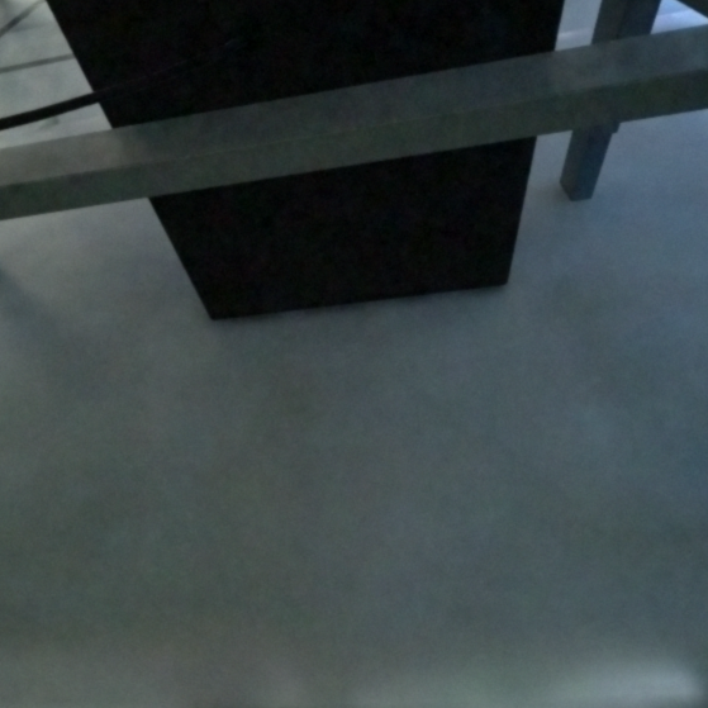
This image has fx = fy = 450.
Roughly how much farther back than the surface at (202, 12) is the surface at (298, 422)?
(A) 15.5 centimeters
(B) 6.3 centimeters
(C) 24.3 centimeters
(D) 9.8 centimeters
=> A
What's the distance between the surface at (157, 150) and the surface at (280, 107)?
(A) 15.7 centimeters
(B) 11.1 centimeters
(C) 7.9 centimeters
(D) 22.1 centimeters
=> B
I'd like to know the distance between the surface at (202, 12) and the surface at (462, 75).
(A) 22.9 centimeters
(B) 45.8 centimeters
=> A
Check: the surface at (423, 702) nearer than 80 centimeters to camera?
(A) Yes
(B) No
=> A
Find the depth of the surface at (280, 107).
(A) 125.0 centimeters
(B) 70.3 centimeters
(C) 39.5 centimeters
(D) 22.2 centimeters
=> C
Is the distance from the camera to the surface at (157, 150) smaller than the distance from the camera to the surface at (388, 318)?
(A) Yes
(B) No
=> A
